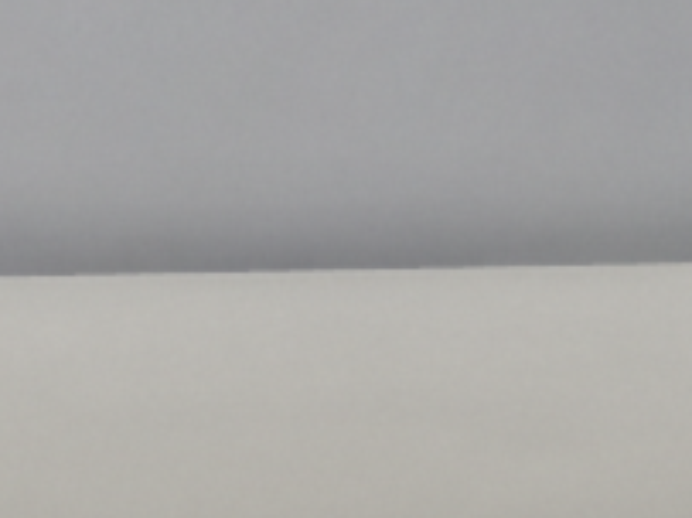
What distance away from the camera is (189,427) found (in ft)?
0.57

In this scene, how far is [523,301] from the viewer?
22.6cm

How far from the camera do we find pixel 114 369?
19.5 centimetres

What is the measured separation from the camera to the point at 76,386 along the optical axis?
189 mm

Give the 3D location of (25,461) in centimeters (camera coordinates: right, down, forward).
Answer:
(-2.5, 1.6, 16.2)

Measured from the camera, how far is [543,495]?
5.93 inches

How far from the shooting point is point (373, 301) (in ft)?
0.75

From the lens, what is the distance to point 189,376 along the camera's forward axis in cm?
19.2

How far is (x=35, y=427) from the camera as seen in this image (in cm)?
17.3

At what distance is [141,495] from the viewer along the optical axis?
15.2cm
